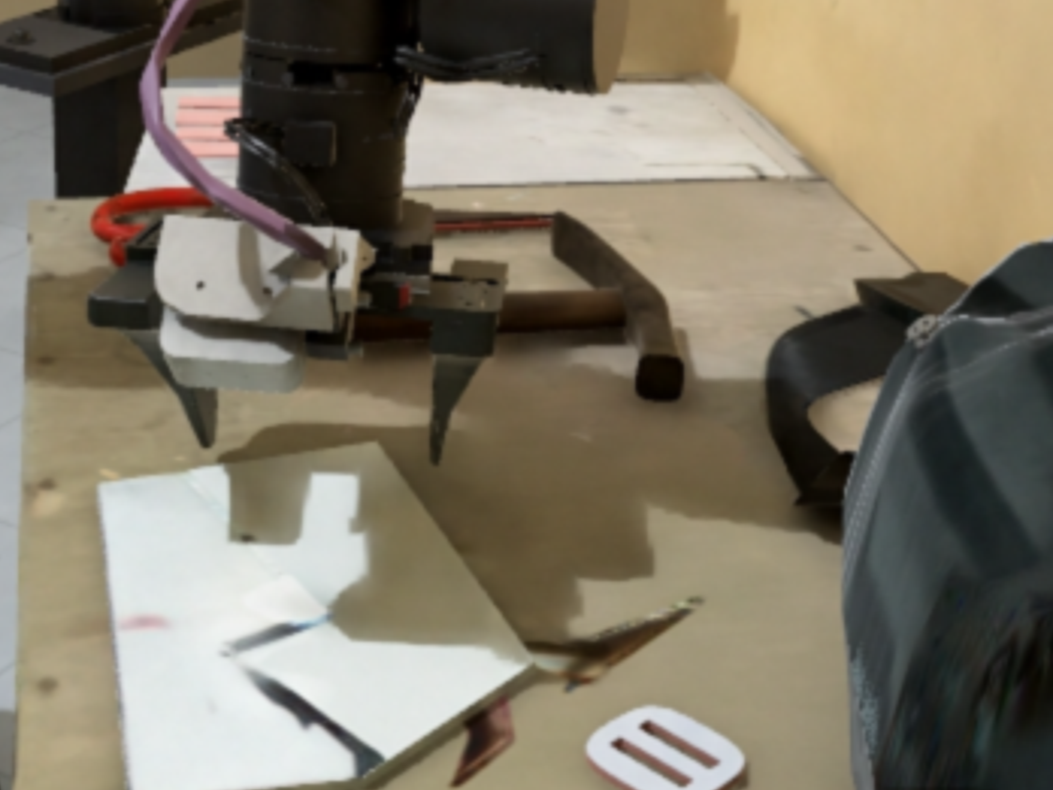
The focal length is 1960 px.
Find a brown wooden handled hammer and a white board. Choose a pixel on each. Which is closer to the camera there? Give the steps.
Brown wooden handled hammer: pixel (642, 298), depth ≈ 87.3 cm
White board: pixel (213, 579), depth ≈ 66.3 cm
Comparison: 66.3 < 87.3
Closer: white board
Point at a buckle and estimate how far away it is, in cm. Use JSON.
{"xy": [627, 773], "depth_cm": 58.4}
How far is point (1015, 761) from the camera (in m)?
0.463
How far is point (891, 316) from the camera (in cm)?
92.5
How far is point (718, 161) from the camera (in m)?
1.123
